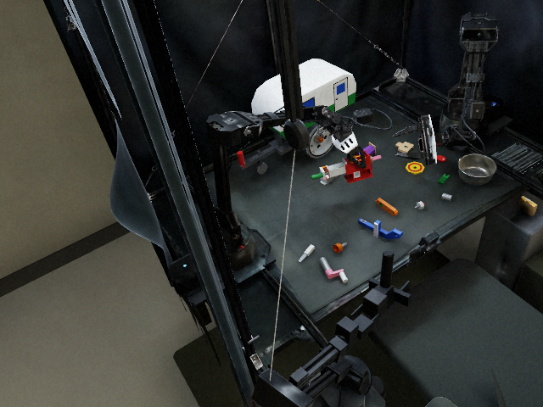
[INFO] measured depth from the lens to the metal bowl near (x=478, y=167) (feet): 5
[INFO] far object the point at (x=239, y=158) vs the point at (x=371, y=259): point at (x=239, y=158)
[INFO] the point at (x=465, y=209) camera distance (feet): 5
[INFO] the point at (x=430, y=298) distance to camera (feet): 5
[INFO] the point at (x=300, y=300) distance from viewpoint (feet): 4
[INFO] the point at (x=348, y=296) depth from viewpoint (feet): 4
